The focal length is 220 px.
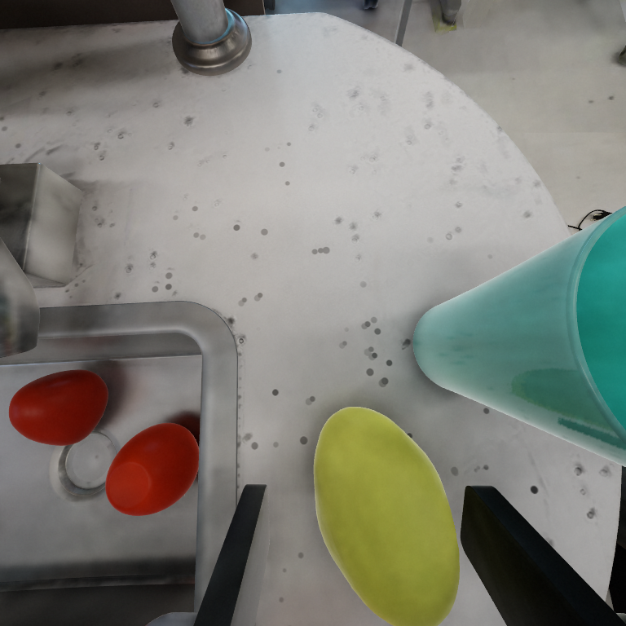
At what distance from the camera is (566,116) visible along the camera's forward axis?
2.551 ft

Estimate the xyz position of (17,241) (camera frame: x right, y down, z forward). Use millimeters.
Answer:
(-121, -29, 90)

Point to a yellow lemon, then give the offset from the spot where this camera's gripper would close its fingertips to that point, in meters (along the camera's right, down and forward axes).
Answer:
(354, 462), offset (-0.004, -0.020, -0.013)

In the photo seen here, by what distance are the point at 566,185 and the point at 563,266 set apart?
1.144 m

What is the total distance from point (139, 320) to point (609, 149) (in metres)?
1.394

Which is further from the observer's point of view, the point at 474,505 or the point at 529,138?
the point at 529,138

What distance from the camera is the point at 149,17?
5.20 inches

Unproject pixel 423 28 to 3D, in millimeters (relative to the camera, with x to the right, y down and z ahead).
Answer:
(427, -1099, 851)

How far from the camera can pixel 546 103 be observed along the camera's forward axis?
788 millimetres

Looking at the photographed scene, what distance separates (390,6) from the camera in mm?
871

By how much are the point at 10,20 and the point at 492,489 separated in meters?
0.329

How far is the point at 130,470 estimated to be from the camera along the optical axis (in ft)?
0.389

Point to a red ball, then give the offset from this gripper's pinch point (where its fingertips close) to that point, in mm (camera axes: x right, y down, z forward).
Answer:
[160, 469], offset (-100, 24, 47)

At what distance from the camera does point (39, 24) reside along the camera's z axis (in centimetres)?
13.3

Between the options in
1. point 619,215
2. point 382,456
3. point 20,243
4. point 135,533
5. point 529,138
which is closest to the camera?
point 619,215

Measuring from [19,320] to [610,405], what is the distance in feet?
0.596

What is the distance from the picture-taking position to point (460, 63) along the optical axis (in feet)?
2.697

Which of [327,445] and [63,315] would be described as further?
[63,315]

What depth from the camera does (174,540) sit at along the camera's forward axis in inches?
5.65
